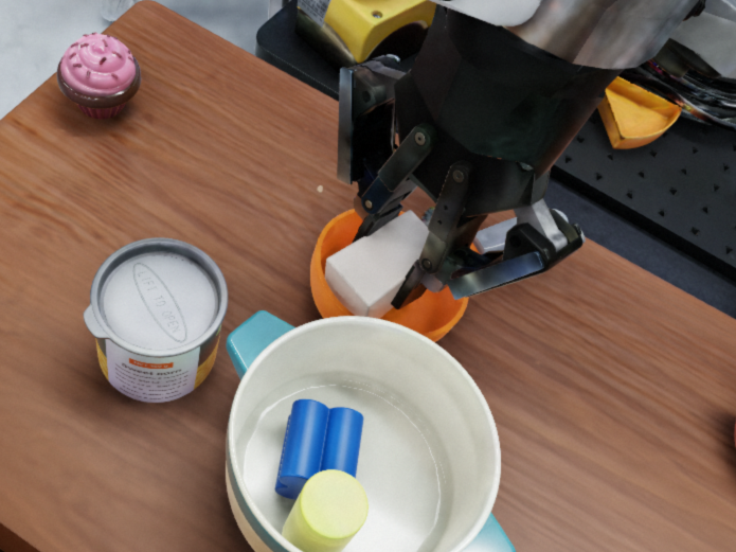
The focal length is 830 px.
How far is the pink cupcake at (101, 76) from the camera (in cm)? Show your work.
True span ≈ 4.6 cm
Endpoints: (69, 46), (127, 100)
Span in the image = √((127 - 69)² + (100 - 46)²) = 79 px
Depth = focal length × true span / span in the image = 830 × 4.6 / 79 = 48.3 cm
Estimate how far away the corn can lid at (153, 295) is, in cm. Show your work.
True span ≈ 6.6 cm
Endpoints: (94, 276), (223, 319)
Span in the image = √((223 - 94)² + (319 - 276)²) = 136 px
Depth = focal length × true span / span in the image = 830 × 6.6 / 136 = 40.3 cm
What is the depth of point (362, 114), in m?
0.406
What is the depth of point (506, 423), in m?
0.456
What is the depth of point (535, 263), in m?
0.357
